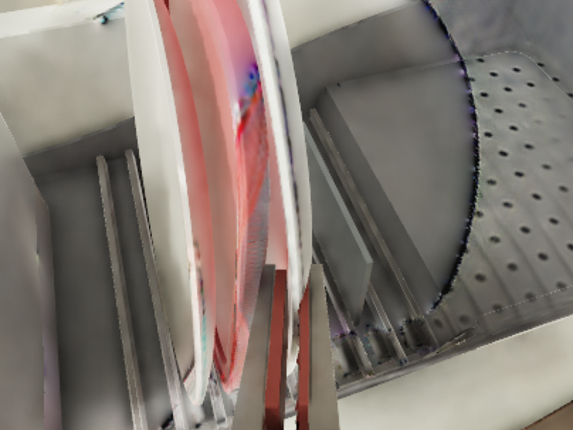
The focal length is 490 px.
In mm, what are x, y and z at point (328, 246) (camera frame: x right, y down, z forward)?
(24, 18, 276)

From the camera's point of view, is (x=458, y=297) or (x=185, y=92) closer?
(x=185, y=92)

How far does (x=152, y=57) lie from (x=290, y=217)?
0.152m

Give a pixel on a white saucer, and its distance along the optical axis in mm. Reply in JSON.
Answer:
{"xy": [155, 81], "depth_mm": 239}

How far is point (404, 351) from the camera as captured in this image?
0.837 ft

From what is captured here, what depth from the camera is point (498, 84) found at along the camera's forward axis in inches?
13.79

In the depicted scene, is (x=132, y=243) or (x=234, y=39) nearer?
(x=234, y=39)

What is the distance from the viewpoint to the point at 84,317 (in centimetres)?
27.4

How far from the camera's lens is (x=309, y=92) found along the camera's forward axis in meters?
0.356

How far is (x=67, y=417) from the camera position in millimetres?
241

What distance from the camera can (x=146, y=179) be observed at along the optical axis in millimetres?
291

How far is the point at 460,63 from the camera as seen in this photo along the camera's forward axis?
1.201ft

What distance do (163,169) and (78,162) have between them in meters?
0.108

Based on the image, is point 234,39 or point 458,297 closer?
point 234,39

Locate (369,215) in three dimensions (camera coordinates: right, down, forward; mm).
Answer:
(52, 0, 301)

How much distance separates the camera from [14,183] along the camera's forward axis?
0.270 meters

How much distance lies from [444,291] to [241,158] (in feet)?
0.575
